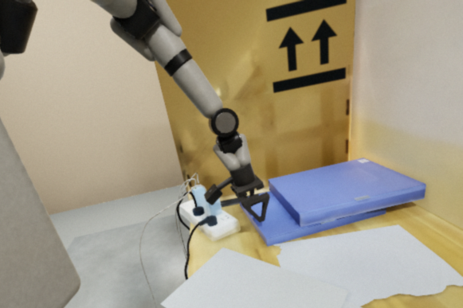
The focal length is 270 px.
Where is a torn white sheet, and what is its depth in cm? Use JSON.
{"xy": [376, 260], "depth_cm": 53.9}
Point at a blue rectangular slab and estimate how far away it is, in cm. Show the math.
Location: (361, 189)
Endpoints: (280, 204), (405, 175)
Span in the image = sqrt((405 - 280)^2 + (204 - 175)^2) = 128 px
Actual span: about 32.7 cm
Distance = focal length * actual span / span in the image = 270 * 32.7 / 128 = 69.0 cm
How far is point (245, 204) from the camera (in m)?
0.625
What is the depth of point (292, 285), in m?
0.521
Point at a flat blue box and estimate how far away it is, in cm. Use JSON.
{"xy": [269, 231], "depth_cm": 66.6}
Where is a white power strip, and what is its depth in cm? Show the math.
Location: (233, 224)
Endpoints: (207, 236), (234, 217)
Span in the image = sqrt((234 - 207)^2 + (236 - 217)^2) = 33 px
Actual span: about 9.3 cm
Distance = focal length * actual span / span in the image = 270 * 9.3 / 33 = 76.1 cm
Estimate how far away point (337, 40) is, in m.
0.762
